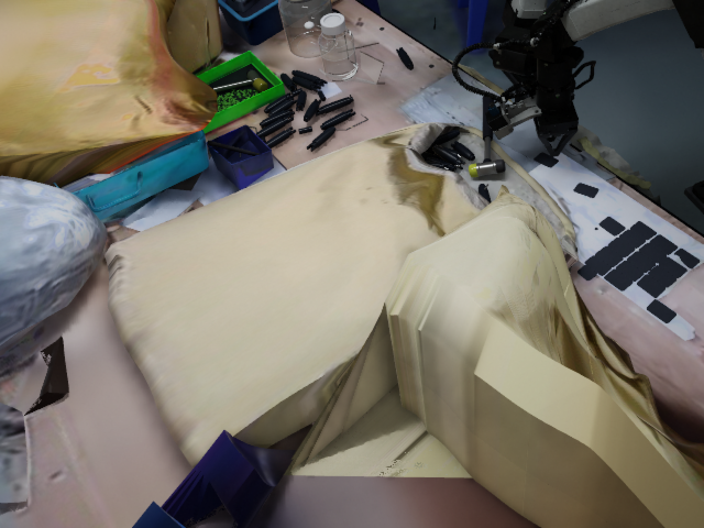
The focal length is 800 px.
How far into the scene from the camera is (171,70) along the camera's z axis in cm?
143.4

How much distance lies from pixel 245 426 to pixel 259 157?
1.897ft

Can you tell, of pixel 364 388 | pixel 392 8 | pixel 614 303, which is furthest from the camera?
pixel 392 8

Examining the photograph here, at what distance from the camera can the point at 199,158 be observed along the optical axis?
1.531 m

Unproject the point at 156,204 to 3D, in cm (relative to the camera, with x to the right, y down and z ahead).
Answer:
(-36.7, -11.3, 151.3)

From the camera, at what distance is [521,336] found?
90.9 centimetres

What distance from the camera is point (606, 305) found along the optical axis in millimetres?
1238

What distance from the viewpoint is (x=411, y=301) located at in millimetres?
977

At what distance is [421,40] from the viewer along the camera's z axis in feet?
9.378

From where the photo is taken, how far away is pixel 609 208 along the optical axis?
1.360 metres

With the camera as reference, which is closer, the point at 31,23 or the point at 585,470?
the point at 585,470

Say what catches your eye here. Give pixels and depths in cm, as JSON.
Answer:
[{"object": "clear bottle", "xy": [344, 54], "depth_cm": 162.7}, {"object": "white sheet", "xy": [630, 267], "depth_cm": 127.5}, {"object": "large beige sack", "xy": [450, 403], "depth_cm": 100.0}]

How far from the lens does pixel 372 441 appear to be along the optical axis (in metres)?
1.141

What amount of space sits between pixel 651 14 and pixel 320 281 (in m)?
2.120

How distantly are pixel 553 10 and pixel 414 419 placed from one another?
0.657 metres

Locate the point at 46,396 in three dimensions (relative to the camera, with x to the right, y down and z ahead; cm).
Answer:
(-47.1, 20.4, 124.0)

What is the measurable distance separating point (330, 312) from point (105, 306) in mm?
444

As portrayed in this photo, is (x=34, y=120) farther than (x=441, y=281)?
Yes
